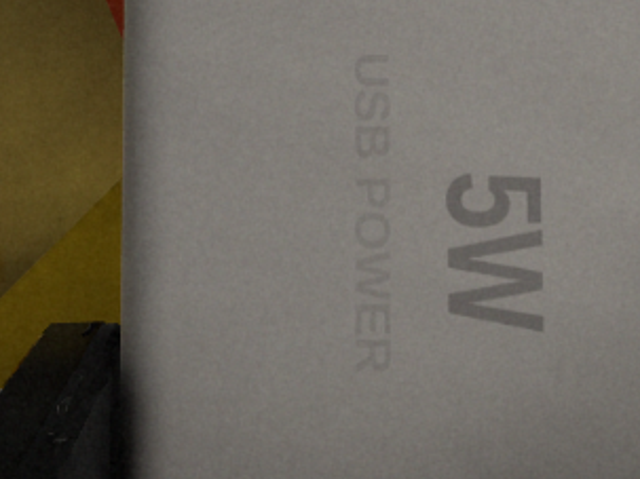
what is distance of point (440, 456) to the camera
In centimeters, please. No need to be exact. It's about 9cm away.
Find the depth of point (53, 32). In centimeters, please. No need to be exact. 20cm.
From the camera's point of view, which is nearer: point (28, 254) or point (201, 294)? Point (201, 294) is closer.
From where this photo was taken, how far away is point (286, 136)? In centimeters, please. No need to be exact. It's 9cm away.
